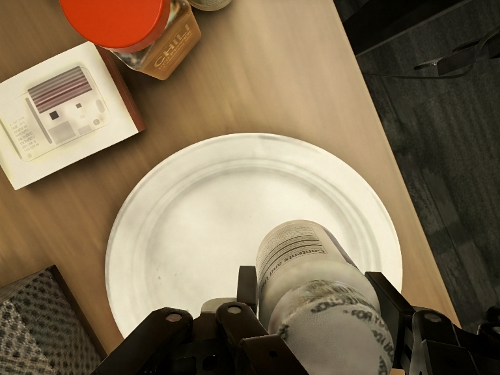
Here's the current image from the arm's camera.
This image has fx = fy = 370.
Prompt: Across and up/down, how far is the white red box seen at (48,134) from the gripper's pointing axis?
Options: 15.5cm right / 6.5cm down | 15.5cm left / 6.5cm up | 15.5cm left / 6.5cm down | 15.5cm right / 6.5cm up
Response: 15.5cm left / 6.5cm up

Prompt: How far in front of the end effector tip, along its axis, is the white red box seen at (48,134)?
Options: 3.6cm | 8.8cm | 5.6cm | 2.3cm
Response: 8.8cm

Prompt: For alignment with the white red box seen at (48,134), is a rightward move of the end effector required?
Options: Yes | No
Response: No

